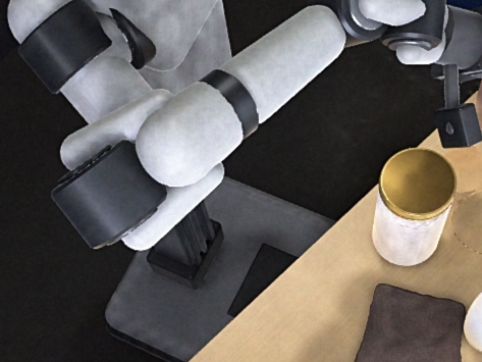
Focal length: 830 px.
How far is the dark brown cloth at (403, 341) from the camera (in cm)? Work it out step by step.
Physical size ~ 12.8 cm
Opposite edges: (363, 332), (461, 356)
Apparent size = sqrt((461 - 363)**2 + (356 - 332)**2) = 101 px
Depth = focal length * physical size / apparent size = 830 * 12.8 / 101 = 105.2 cm
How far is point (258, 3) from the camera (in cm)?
248.4
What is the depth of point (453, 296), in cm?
109.4
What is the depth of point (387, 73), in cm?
235.8
